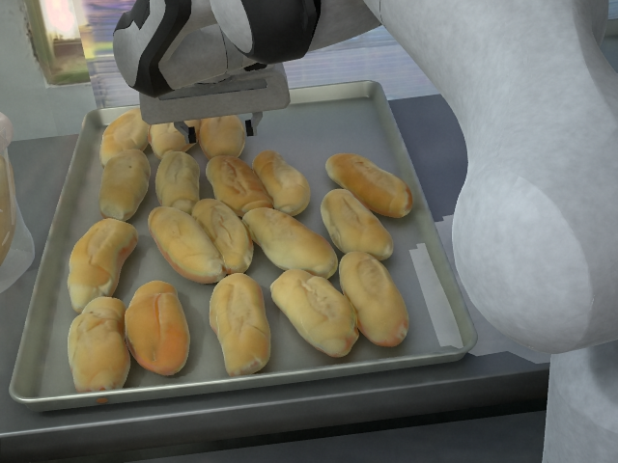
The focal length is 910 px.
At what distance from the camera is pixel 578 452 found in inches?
20.89

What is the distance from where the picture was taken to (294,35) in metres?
0.637

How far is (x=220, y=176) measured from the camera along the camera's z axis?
46.54 inches

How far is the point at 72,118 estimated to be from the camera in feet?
4.900

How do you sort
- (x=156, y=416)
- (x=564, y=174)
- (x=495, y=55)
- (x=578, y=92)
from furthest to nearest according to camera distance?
(x=156, y=416)
(x=495, y=55)
(x=578, y=92)
(x=564, y=174)

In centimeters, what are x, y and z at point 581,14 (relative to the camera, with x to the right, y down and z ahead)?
(13.9, -11.1, 46.4)

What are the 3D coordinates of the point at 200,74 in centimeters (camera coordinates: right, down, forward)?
(-12.3, -17.8, 103.0)

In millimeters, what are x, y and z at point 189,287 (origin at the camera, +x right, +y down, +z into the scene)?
(-135, 64, 1028)

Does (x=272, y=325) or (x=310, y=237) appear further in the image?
(x=310, y=237)

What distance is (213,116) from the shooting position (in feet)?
4.008

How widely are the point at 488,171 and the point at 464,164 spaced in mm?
810

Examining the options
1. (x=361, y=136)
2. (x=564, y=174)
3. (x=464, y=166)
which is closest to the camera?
(x=564, y=174)

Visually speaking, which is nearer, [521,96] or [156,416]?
[521,96]

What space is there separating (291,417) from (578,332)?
50.8 centimetres

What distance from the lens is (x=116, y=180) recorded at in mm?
1159

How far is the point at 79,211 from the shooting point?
119.4cm

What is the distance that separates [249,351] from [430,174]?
0.433 m

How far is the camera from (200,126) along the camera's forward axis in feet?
4.389

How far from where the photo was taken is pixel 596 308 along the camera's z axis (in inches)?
15.50

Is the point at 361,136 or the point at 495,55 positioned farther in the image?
the point at 361,136

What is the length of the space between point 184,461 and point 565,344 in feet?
4.508

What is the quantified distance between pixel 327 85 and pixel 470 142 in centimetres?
95.9

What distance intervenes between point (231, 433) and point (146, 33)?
0.413 metres
